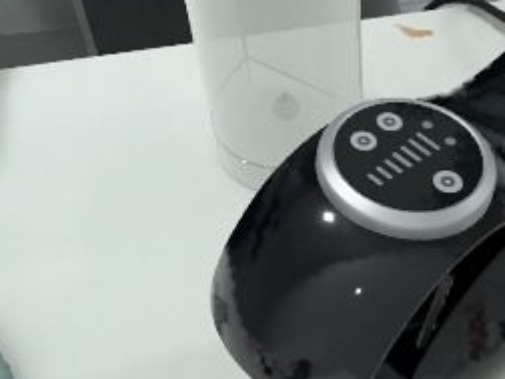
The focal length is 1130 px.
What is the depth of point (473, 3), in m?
0.76
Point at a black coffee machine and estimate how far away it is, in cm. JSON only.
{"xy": [481, 223], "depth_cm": 35.7}
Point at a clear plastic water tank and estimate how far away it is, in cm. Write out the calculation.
Position in the image: (253, 5)
Edges: (194, 41), (360, 7)
Span in pixels = √((360 − 194)² + (41 − 7)²) = 169 px
Real span ≈ 9.1 cm
Distance = focal length × real span ÷ span in pixels = 1130 × 9.1 ÷ 169 = 60.8 cm
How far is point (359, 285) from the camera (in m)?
0.34
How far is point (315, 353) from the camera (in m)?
0.35
